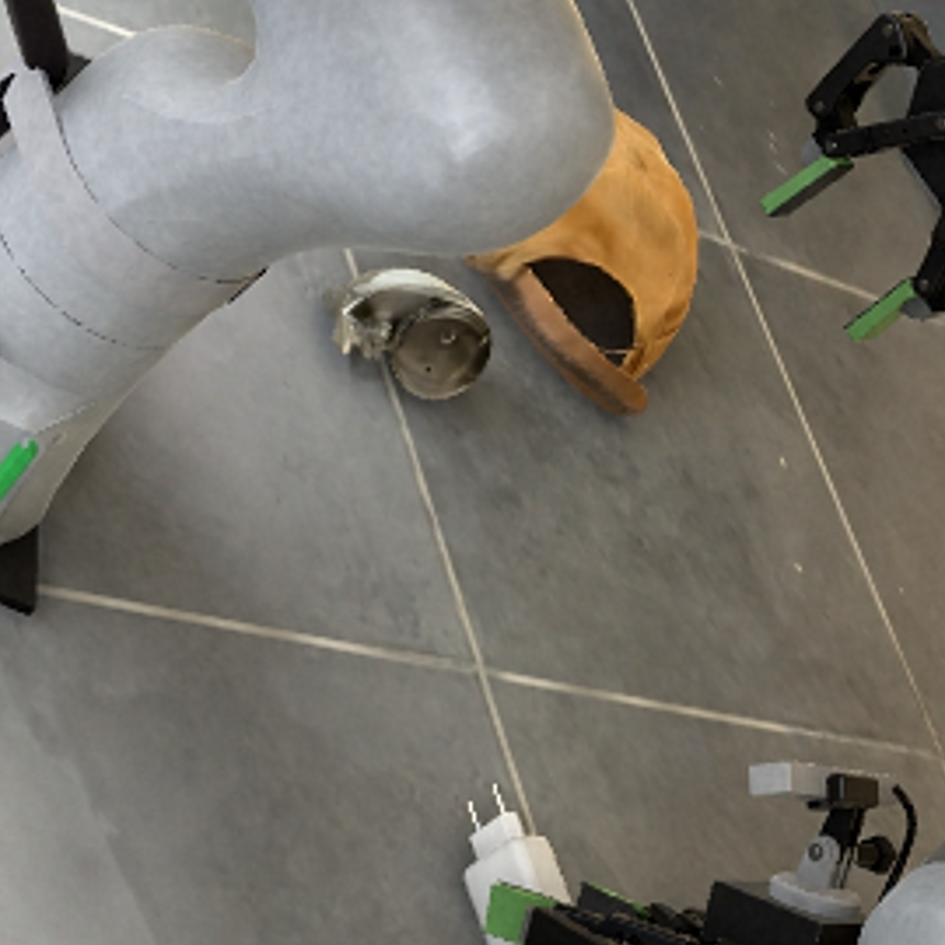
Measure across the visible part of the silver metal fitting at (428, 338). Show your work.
True size ≈ 10.0 cm
Edges: (334, 283), (482, 369)
Size in the image = √((482 - 334)² + (369 - 283)²) = 171 px
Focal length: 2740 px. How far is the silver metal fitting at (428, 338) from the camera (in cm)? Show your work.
Depth = focal length × true size / size in the image = 2740 × 10.0 / 171 = 160.2 cm
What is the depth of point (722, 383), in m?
1.772
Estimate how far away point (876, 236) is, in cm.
205.7
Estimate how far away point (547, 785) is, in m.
1.409
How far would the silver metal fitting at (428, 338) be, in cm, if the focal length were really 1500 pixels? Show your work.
Depth = focal length × true size / size in the image = 1500 × 10.0 / 171 = 87.7 cm
